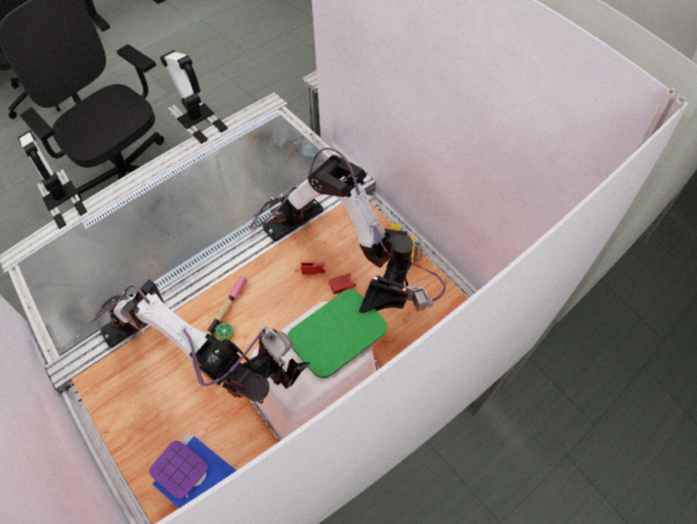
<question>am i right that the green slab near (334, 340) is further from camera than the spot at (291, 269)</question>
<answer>Nope.</answer>
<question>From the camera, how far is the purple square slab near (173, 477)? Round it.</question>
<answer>125cm.</answer>
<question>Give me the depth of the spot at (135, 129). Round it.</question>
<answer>241cm.</answer>
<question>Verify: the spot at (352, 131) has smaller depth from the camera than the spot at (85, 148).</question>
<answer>Yep.</answer>
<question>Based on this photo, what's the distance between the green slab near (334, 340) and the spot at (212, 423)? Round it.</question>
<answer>42cm.</answer>
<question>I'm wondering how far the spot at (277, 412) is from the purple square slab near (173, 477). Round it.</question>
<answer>31cm.</answer>
